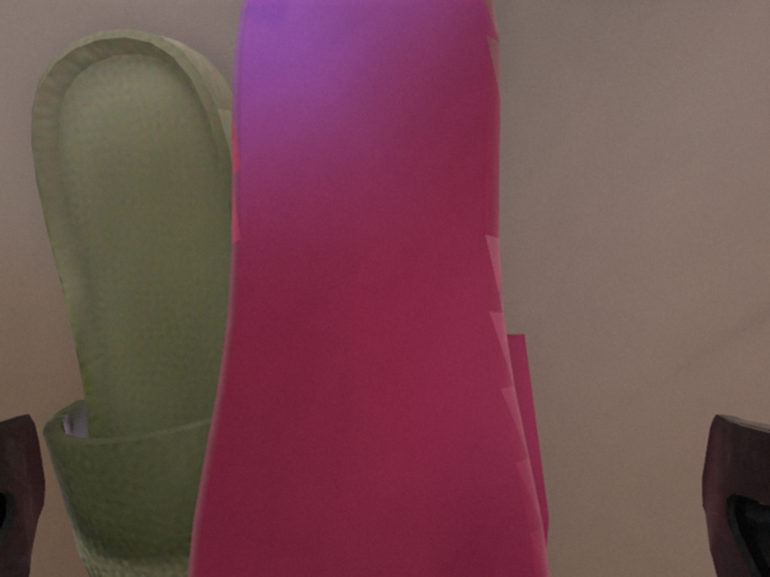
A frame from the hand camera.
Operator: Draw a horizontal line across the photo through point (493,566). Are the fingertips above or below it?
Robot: above
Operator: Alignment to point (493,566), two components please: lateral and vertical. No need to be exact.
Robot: right: 3cm; down: 6cm
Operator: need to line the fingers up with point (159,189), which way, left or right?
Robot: left
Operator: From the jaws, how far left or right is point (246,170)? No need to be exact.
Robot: left: 3cm
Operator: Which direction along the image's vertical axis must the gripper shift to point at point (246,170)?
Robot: up
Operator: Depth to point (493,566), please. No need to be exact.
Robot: roughly 16cm
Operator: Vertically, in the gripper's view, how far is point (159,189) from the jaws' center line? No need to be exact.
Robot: up: 2cm
